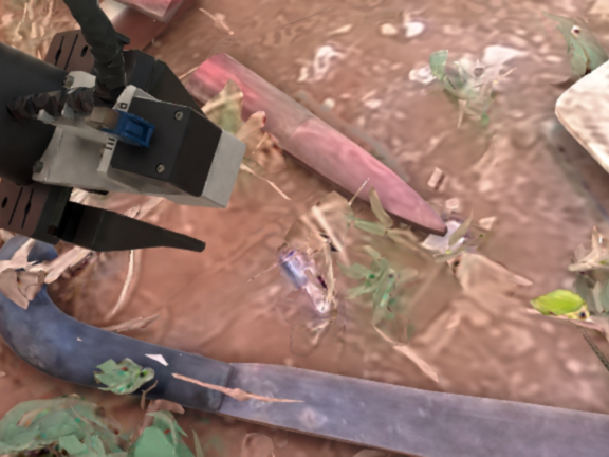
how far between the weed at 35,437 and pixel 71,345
5.7 cm.
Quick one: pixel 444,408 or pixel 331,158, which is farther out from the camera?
Pixel 331,158.
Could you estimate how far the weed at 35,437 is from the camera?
49.3 cm.
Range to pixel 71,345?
52.7 cm.
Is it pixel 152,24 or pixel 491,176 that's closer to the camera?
Pixel 491,176.
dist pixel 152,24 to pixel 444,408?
35.2 cm.
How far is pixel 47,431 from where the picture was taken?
50.5 cm.
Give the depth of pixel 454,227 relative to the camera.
56.7 cm.
